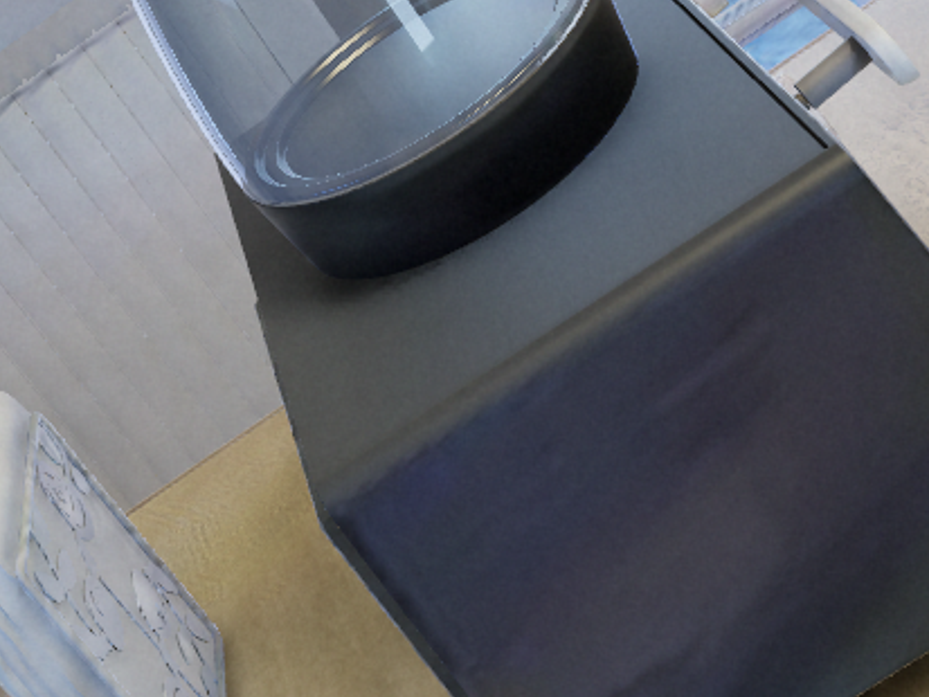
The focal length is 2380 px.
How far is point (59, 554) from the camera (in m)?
1.04
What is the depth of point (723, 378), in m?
0.77
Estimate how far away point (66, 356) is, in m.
2.37
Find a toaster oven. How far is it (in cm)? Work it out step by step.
Pixel: (628, 581)
Opposite edges: (324, 533), (906, 221)
Size in pixels = sqrt((906 - 324)^2 + (533 - 221)^2) = 660 px
True size ≈ 21.2 cm
Distance = focal length * true size / size in pixels = 2380 * 21.2 / 660 = 76.4 cm
